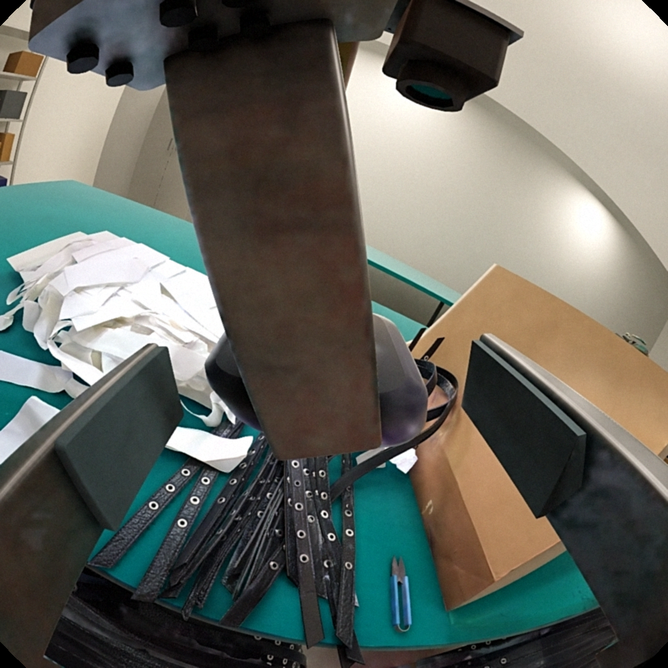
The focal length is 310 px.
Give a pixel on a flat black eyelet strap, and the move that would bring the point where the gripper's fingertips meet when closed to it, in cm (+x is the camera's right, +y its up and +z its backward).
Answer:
(178, 539), offset (-14.7, -18.6, -15.3)

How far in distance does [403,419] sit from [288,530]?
300 mm

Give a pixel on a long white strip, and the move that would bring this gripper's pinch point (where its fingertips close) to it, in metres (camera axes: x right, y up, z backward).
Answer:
(21, 368), offset (-0.410, -0.034, -0.187)

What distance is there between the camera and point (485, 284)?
59.5 cm

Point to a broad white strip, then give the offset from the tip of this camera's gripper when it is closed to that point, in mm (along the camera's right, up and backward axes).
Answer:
(113, 269), offset (-325, 108, -303)

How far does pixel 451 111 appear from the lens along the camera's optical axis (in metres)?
0.061

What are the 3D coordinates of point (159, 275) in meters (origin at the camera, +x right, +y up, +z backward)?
(-0.281, 0.094, -0.445)

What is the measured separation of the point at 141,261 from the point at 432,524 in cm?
58.8

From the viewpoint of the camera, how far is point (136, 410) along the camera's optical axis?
5.6cm

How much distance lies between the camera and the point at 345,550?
296 mm

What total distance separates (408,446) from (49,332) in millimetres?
533

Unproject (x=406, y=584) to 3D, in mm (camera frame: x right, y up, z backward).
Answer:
(84, -291, -275)

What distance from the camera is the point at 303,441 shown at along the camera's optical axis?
0.192ft

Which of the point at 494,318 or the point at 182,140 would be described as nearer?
the point at 182,140

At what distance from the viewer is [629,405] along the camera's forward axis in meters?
0.218

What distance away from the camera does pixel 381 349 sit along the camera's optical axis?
0.080 metres

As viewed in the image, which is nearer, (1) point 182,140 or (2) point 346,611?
(1) point 182,140

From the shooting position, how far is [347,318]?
1.80 inches

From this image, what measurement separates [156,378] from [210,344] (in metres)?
0.382
